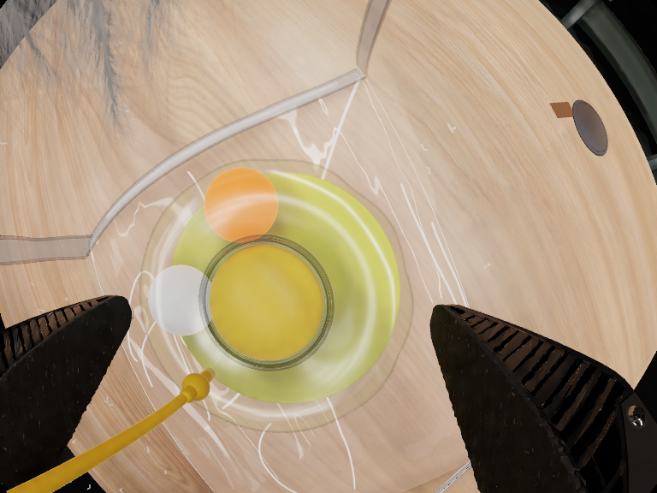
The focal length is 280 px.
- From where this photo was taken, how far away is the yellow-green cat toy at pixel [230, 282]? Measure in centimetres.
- Maybe 7.0 cm.
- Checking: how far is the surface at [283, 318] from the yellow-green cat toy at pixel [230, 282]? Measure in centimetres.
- approx 1.7 cm
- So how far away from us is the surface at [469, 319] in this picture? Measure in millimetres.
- I'd say 60 mm.
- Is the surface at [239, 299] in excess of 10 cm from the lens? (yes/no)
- no
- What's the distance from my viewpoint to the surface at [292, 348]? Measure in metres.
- 0.071 m, roughly.
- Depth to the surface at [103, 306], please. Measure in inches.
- I'd say 2.4 in.
